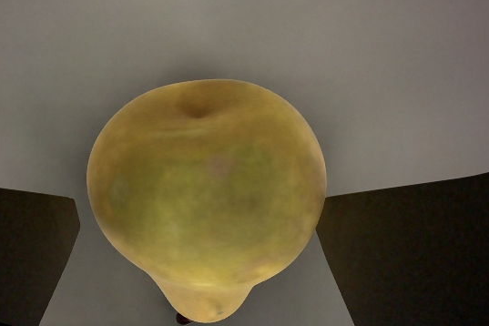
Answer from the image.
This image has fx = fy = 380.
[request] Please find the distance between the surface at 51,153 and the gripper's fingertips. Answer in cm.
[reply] around 7.6 centimetres
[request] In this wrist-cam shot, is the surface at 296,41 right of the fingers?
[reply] yes
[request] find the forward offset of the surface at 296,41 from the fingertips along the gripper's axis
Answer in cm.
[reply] around 6.3 centimetres
